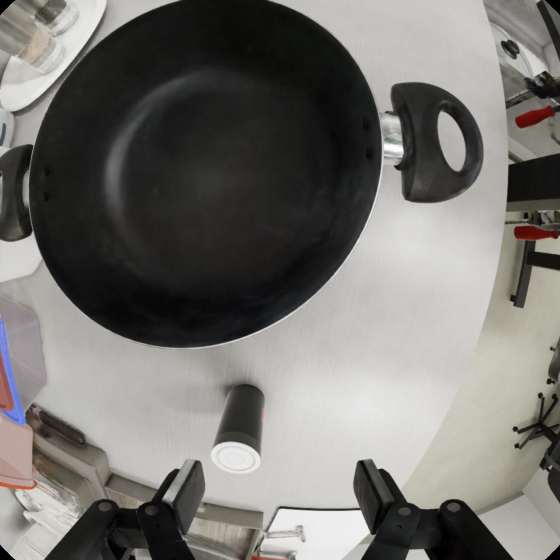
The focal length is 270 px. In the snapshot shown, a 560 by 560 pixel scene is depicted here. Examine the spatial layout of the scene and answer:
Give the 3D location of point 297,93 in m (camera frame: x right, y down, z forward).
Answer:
(0.016, -0.170, 0.200)

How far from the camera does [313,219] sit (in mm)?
229

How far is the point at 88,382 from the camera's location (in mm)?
267

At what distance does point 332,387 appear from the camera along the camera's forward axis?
0.265 meters

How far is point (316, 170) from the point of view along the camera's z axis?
22.4 cm

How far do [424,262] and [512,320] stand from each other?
1690 mm

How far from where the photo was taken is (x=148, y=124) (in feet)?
0.700

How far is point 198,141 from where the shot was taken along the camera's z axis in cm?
21.8

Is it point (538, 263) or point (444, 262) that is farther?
point (538, 263)

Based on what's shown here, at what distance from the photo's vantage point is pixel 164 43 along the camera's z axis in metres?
0.145

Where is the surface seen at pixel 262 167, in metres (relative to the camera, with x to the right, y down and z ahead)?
(-0.015, -0.101, 0.224)

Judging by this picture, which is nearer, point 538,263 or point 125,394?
point 125,394

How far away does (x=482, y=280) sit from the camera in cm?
24.6

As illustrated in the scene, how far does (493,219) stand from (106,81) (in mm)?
417

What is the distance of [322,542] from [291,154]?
24.76 inches

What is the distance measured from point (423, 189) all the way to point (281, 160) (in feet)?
0.438

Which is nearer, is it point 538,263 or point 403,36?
point 403,36
